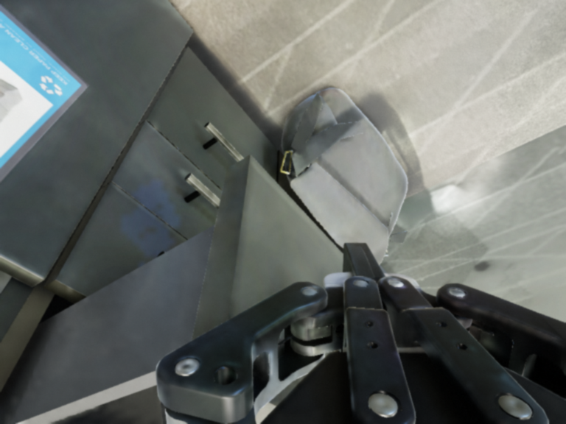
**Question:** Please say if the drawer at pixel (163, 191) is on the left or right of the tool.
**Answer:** Left

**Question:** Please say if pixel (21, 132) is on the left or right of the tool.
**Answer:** Left

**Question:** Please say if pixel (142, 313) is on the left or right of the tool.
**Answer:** Left

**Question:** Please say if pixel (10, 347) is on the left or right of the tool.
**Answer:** Left

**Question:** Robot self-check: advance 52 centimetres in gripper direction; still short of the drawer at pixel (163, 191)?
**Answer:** No

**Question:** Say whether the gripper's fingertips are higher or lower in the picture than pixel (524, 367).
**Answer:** Higher

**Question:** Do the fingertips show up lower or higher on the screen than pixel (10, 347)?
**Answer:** Higher

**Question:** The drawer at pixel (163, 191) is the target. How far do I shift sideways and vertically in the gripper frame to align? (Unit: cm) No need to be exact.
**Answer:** 20 centimetres left, then 5 centimetres down

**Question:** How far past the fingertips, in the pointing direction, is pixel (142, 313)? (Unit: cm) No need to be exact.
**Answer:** 4 centimetres

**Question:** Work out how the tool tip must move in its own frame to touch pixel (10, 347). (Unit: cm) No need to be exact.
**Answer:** 25 centimetres left, then 12 centimetres down, then 9 centimetres forward

